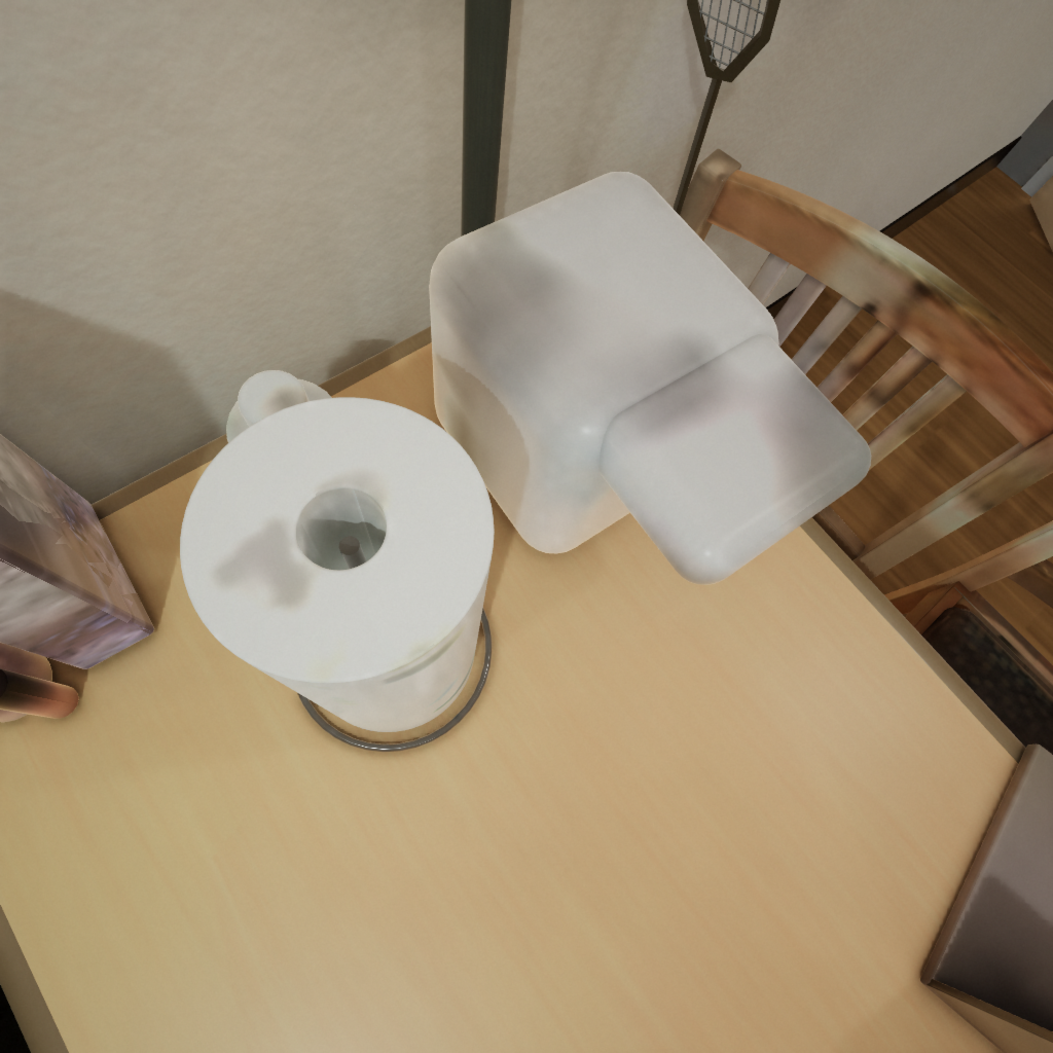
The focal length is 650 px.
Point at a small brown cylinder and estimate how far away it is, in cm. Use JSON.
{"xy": [44, 696], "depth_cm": 47.5}
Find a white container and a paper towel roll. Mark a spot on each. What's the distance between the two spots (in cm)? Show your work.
White container: pixel (594, 421), depth ≈ 40.5 cm
Paper towel roll: pixel (363, 627), depth ≈ 28.1 cm
Difference across the image ≈ 15.7 cm
Depth difference = 40.5 - 28.1 = 12.4 cm
Total distance = √(difference across the image² + depth difference²) = √(15.7² + 12.4²) = 20.0 cm
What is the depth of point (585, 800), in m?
0.533
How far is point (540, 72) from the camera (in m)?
0.552
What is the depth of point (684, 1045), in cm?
47.9
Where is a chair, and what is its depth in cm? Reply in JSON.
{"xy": [895, 288], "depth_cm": 66.7}
